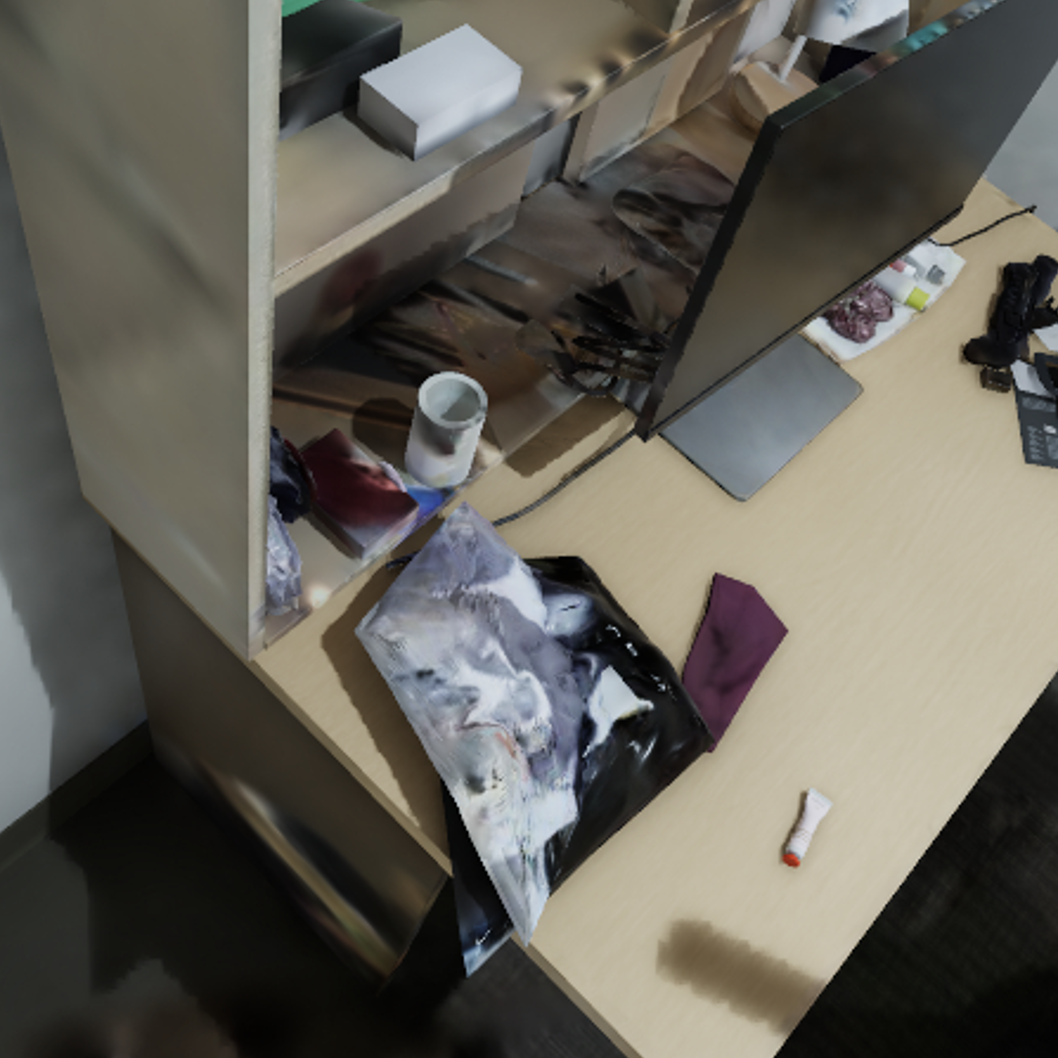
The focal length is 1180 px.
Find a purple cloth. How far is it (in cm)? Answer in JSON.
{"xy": [732, 630], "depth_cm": 116.3}
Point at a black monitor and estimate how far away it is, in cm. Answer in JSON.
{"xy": [749, 420], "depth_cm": 131.2}
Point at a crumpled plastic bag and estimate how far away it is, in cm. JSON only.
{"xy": [611, 654], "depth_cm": 109.4}
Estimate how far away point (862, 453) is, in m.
1.33
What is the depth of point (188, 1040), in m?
1.58
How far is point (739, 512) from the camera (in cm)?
125.3
